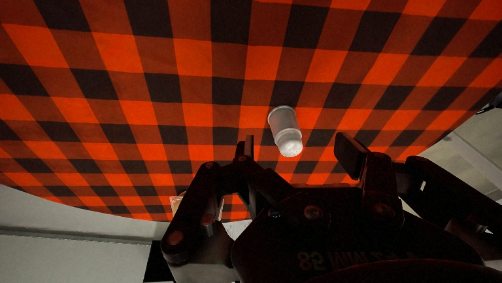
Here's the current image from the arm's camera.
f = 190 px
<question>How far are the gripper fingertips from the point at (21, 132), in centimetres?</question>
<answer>38.6</answer>
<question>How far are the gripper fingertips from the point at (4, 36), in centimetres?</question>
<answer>30.8</answer>
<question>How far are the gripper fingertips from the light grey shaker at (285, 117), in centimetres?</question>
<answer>9.3</answer>
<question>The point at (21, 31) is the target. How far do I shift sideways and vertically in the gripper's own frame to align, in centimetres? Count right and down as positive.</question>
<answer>[-27.0, -8.7]</answer>
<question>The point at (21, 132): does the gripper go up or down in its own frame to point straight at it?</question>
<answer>down</answer>
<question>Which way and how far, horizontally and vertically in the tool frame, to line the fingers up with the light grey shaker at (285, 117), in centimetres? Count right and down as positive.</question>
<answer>[0.7, 1.1]</answer>
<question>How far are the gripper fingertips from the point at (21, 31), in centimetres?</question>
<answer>29.1</answer>
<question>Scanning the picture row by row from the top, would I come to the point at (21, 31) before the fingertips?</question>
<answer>yes</answer>
